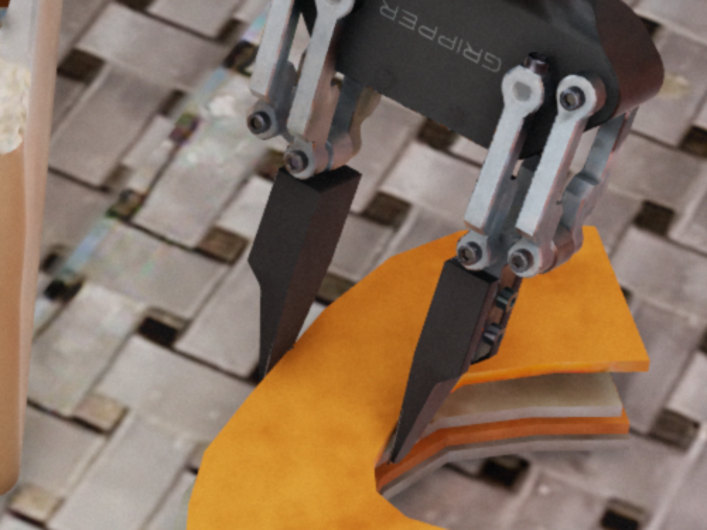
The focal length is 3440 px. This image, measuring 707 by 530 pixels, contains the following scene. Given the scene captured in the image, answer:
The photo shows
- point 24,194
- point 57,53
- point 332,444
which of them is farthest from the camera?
point 57,53

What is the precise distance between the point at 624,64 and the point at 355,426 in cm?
12.1

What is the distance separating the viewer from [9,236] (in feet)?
2.558

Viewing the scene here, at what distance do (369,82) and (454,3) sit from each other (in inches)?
1.21

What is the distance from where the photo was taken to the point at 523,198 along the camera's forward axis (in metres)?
0.809

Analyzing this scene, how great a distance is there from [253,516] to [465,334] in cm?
6.7

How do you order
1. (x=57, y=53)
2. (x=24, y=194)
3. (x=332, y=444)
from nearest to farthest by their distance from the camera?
(x=24, y=194) < (x=332, y=444) < (x=57, y=53)

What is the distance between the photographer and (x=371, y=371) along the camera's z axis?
2.785 ft

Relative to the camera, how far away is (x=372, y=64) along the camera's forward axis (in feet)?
2.627

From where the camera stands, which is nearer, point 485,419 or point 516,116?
point 516,116

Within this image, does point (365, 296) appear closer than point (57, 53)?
Yes

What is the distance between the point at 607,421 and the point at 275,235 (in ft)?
0.345

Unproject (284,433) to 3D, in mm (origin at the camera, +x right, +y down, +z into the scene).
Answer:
(-17, 41, 834)

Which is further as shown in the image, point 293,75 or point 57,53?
point 57,53

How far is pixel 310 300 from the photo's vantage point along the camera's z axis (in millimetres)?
849

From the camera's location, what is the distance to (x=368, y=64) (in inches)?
31.54

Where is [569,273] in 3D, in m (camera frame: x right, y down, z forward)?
(0.055, 0.002, 0.874)

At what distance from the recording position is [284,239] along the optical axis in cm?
82.8

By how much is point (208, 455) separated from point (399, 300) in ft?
0.229

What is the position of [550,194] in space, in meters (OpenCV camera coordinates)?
(0.045, -0.016, 0.779)

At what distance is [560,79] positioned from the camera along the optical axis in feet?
2.548

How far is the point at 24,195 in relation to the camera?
77.6 centimetres

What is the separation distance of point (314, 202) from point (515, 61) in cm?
6.9
